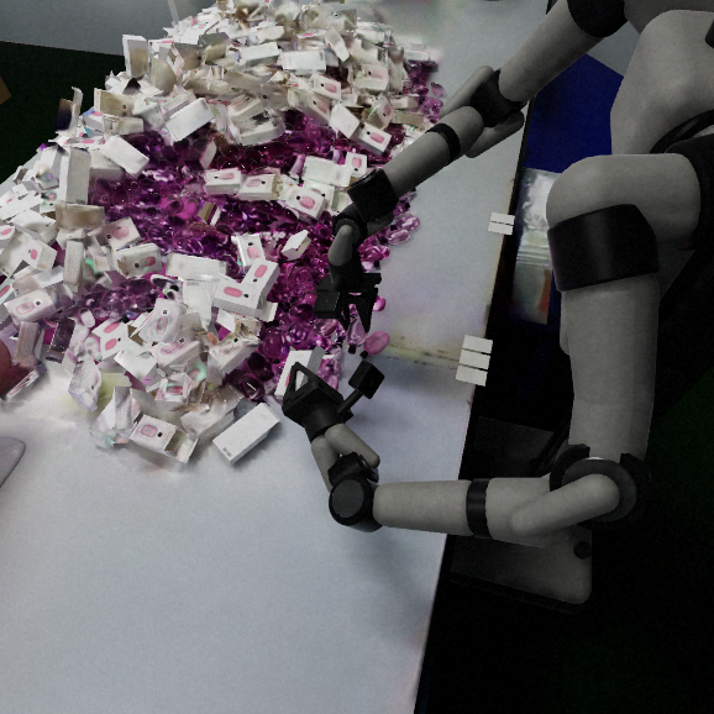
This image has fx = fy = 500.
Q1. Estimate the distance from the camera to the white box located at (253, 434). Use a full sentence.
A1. From the viewpoint of this photo, the white box located at (253, 434) is 84.9 cm away.

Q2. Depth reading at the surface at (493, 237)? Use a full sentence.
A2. From where the picture was taken, the surface at (493, 237) is about 118.9 cm away.

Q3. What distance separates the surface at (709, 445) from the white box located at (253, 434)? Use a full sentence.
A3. The surface at (709, 445) and the white box located at (253, 434) are 159.4 cm apart.

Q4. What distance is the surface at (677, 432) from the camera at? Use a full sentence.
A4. Relative to the camera, the surface at (677, 432) sits at a depth of 168.7 cm.

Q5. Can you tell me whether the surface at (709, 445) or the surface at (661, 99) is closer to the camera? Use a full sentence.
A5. Of the surface at (709, 445) and the surface at (661, 99), nearest the camera position is the surface at (661, 99).

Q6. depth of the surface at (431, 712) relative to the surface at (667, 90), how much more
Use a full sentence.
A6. The front-to-back separation from the surface at (667, 90) back to the surface at (431, 712) is 76.9 cm.

